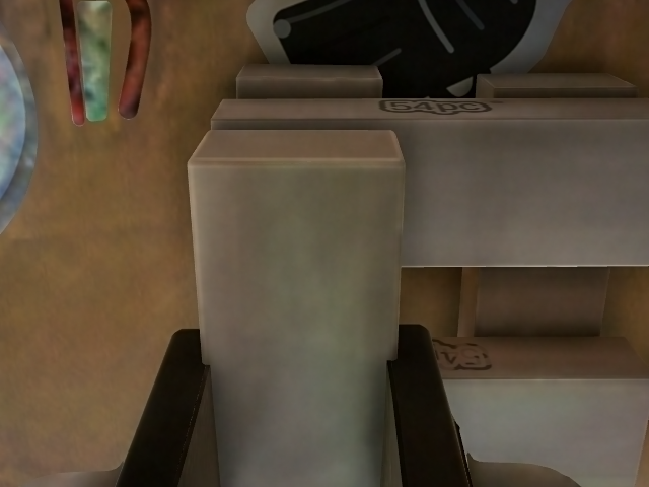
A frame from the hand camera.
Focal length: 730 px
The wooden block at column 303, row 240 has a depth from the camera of 0.084 m.
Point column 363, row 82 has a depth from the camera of 0.122 m.
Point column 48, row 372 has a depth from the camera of 0.160 m.
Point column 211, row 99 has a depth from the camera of 0.138 m.
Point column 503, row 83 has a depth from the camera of 0.126 m.
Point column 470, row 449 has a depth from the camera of 0.132 m.
